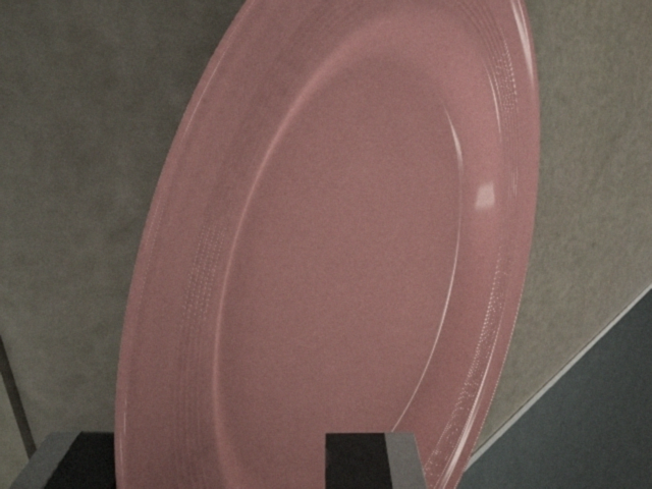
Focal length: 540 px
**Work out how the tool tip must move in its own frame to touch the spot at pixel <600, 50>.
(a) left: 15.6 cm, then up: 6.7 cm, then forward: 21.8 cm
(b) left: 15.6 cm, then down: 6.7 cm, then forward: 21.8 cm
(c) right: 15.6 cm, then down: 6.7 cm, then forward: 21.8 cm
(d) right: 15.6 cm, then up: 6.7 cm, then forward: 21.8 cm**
(d) right: 15.6 cm, then up: 6.7 cm, then forward: 21.8 cm

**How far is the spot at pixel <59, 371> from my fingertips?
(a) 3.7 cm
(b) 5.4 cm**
(b) 5.4 cm

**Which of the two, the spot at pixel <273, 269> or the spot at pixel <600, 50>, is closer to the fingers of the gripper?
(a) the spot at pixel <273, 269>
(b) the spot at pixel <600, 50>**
(a) the spot at pixel <273, 269>

